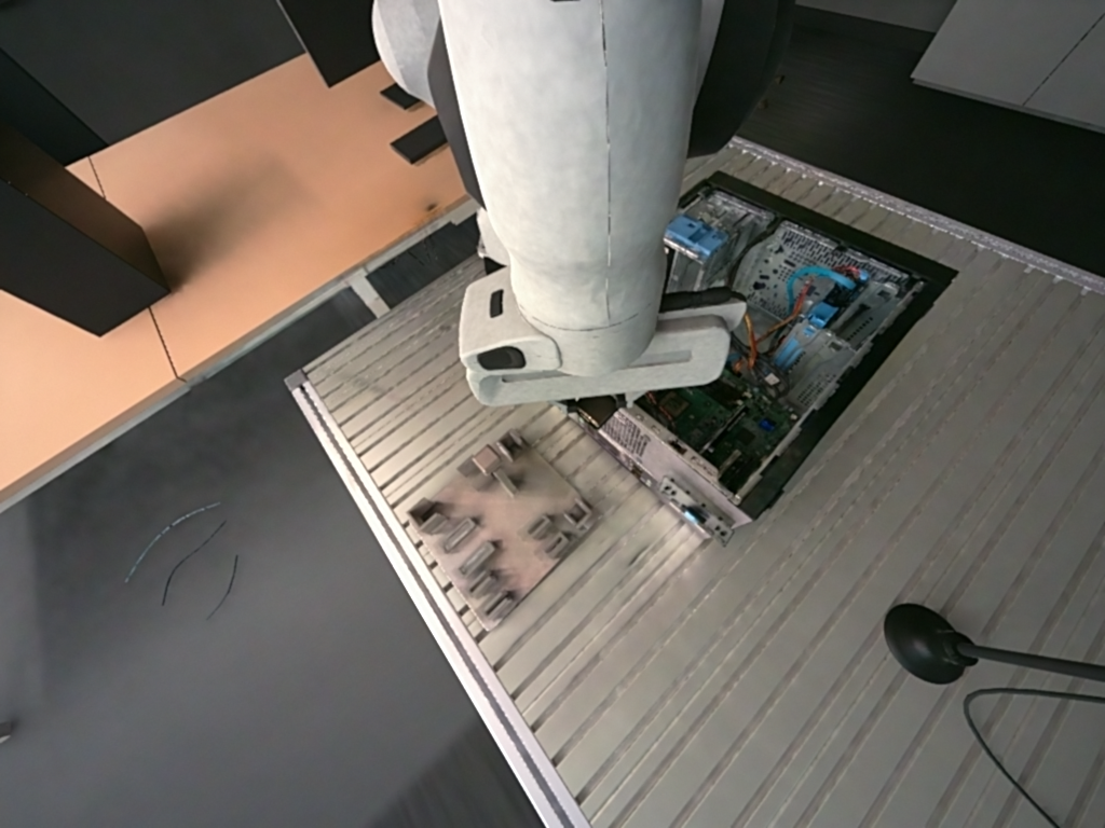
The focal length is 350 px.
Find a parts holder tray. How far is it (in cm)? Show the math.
Pixel: (505, 538)
Endpoints: (445, 574), (553, 466)
Apparent span = sqrt((553 - 445)^2 + (574 - 466)^2) = 153 px
Physical span: about 22.2 cm
Distance = focal length * physical span / apparent span = 350 * 22.2 / 153 = 50.8 cm
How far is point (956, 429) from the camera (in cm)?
52.5
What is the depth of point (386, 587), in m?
1.270
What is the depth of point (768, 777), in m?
0.395
